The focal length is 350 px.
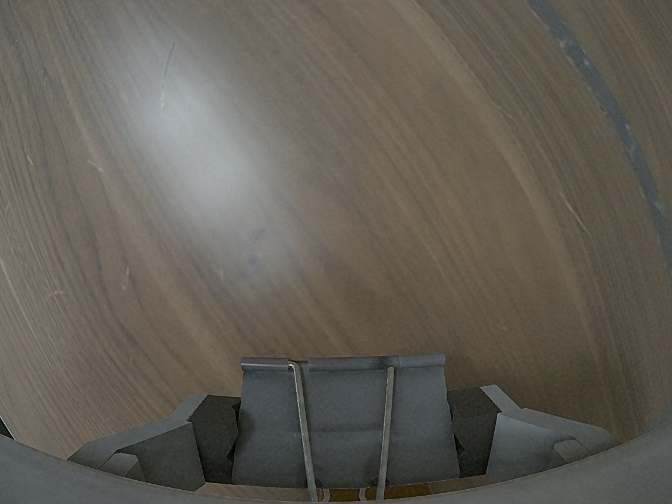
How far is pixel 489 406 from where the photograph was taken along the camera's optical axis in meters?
0.068

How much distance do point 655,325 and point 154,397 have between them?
1.017ft

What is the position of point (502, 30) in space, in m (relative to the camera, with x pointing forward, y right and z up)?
(0.146, 0.090, 0.119)

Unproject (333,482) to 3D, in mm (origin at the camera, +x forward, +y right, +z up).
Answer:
(63, 0, -49)

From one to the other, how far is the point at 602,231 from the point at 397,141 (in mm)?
125

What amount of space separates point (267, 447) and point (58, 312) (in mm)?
169

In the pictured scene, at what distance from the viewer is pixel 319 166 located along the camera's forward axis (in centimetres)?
15.1

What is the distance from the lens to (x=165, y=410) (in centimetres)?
15.9

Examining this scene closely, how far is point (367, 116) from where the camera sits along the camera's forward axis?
150 millimetres

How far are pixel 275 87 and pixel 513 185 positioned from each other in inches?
4.82

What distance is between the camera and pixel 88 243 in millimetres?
152

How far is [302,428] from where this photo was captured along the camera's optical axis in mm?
71

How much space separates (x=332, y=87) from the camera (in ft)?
0.488

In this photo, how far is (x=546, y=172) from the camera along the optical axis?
0.497 ft

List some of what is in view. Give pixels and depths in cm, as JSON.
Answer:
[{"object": "binder clip", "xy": [345, 407], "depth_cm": 7.7}]
